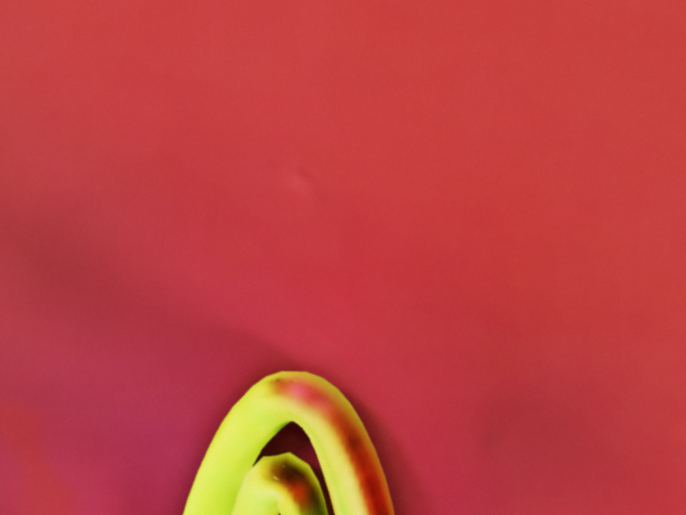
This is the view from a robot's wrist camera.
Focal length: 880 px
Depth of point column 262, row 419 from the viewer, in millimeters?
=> 113 mm
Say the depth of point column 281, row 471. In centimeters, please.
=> 11.4 cm
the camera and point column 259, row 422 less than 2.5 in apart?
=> no
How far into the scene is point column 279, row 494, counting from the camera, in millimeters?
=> 114 mm
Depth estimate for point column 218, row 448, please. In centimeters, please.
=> 11.5 cm
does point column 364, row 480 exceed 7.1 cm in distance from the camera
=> yes
